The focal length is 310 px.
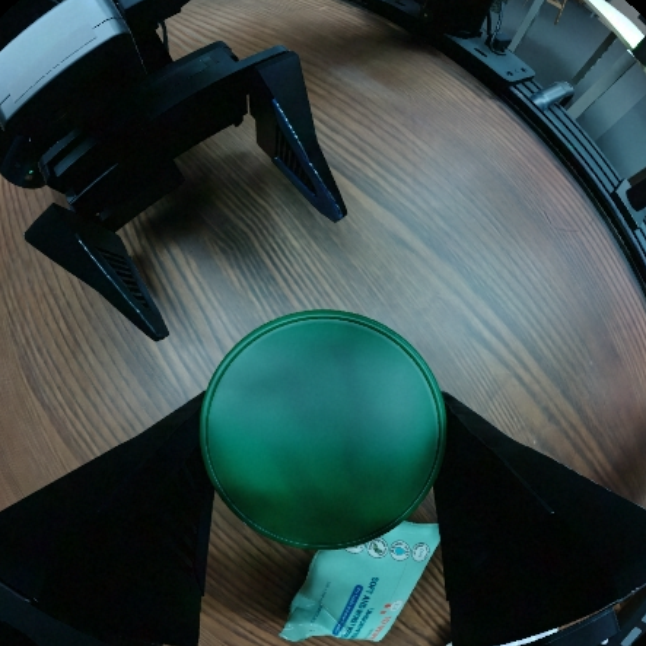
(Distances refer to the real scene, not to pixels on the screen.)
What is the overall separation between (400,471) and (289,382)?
3.8 centimetres

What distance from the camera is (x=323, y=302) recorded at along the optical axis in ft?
0.604

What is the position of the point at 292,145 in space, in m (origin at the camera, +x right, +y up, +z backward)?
(-0.013, 0.077, -0.121)

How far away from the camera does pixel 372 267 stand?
18.8 centimetres

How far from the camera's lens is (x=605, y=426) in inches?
6.92

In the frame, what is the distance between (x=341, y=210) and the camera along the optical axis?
133 mm

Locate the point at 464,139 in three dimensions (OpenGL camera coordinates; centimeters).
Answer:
(11.4, 15.1, -20.9)

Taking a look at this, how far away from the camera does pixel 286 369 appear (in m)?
0.079

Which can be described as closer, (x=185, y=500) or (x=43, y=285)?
(x=185, y=500)

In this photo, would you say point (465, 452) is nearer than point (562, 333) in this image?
Yes

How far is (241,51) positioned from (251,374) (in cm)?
32.2

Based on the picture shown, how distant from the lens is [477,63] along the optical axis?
0.201 meters

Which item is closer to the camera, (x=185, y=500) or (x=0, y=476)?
(x=185, y=500)

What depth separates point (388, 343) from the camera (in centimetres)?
8.1

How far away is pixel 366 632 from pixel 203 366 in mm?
202

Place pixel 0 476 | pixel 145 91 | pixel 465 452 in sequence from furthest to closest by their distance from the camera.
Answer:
pixel 0 476
pixel 145 91
pixel 465 452

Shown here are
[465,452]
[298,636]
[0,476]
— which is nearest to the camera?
[465,452]

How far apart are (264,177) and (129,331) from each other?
137 millimetres

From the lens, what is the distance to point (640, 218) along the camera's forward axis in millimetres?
178

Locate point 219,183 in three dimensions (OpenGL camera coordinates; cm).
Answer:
(-7.1, 9.8, -19.6)

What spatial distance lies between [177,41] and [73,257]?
1.076 ft

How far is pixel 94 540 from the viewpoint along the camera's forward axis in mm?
30

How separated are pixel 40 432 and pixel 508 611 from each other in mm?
289
